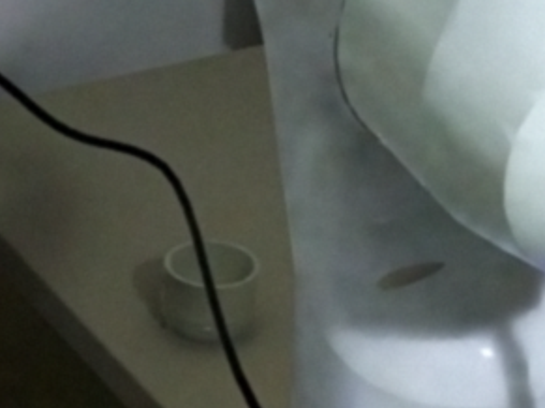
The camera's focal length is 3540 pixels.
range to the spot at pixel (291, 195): 4.2 feet
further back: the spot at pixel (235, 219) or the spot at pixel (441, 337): the spot at pixel (235, 219)
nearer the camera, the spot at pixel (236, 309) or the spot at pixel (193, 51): the spot at pixel (236, 309)
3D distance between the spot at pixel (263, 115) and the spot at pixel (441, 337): 4.5 feet
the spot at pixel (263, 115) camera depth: 8.6 feet
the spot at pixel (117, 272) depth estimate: 7.9 feet
